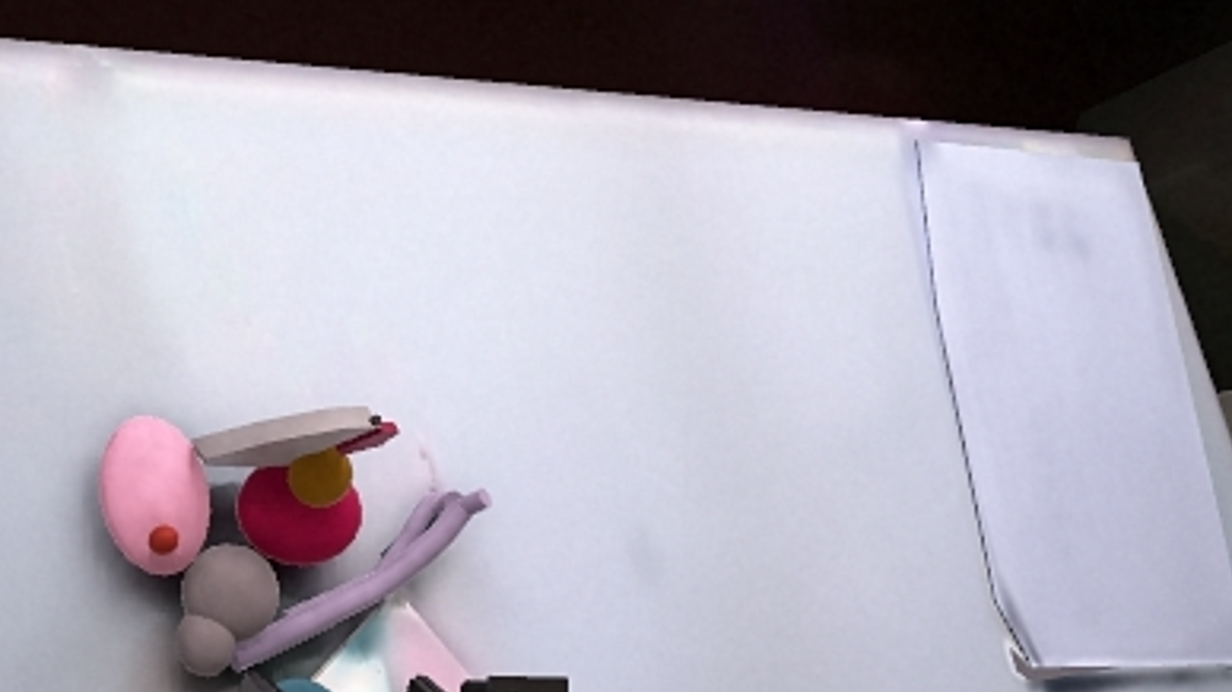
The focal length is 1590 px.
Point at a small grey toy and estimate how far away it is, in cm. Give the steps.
Position in the image: (246, 595)
Edge pixels: (177, 645), (264, 558)
Apparent span = √((264 - 177)² + (645 - 558)²) = 123 px
Real span ≈ 4.2 cm
Depth = focal length · real span / apparent span = 1590 · 4.2 / 123 = 54.3 cm
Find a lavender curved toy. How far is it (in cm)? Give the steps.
Position in the image: (312, 614)
Edge pixels: (258, 663), (481, 488)
Apparent span = √((481 - 258)² + (663 - 488)²) = 283 px
Real span ≈ 10.3 cm
Depth = focal length · real span / apparent span = 1590 · 10.3 / 283 = 57.9 cm
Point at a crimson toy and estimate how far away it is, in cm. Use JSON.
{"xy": [303, 468], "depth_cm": 54.6}
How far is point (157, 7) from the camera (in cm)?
155.0
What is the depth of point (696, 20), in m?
2.009
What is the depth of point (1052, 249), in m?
0.913
